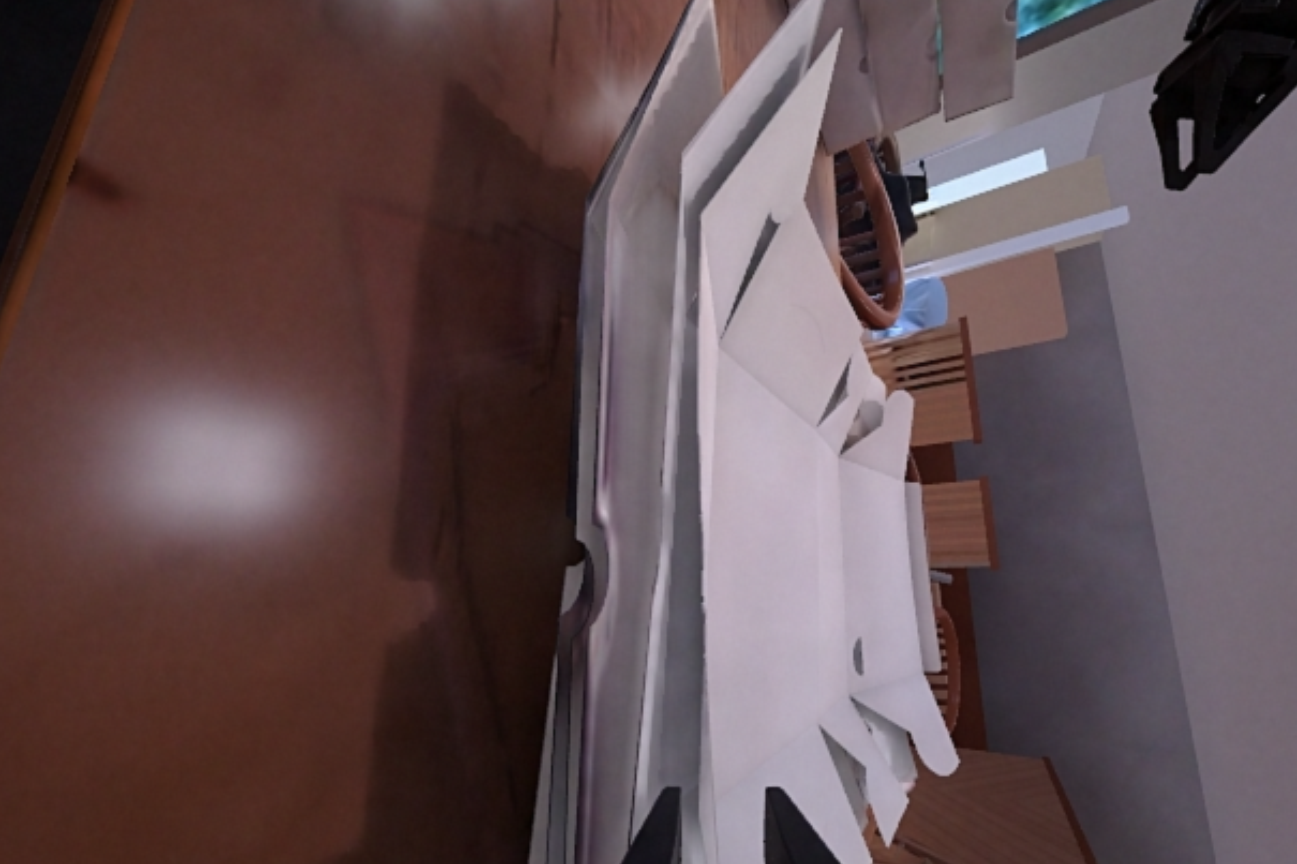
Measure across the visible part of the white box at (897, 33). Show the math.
Actual span ~ 7.6 cm
Edges: (864, 36), (938, 30)
Apparent span = sqrt((938 - 864)**2 + (36 - 30)**2) = 74 px
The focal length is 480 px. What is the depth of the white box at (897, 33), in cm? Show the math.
Distance from the camera = focal length * actual span / apparent span = 480 * 7.6 / 74 = 49.3 cm
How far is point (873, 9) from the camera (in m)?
0.482
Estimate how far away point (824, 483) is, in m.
0.292
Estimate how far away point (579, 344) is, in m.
0.101
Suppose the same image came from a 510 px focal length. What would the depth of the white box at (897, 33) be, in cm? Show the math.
Distance from the camera = focal length * actual span / apparent span = 510 * 7.6 / 74 = 52.4 cm
